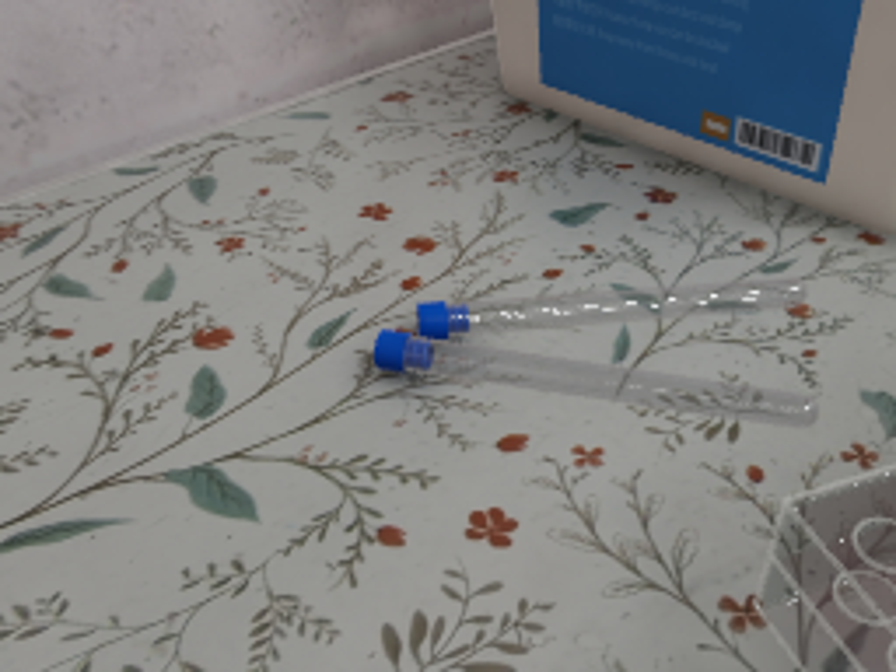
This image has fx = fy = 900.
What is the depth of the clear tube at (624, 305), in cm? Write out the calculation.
Actual size ≈ 14.6 cm
Edge pixels: (448, 319), (808, 292)
Size in the image = √((808 - 448)² + (319 - 292)²) = 361 px
Distance from the camera = focal length · actual size / size in the image = 900 · 14.6 / 361 = 36.4 cm
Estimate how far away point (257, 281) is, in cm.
39.0
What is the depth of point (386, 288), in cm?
38.6
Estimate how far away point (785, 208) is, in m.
0.441
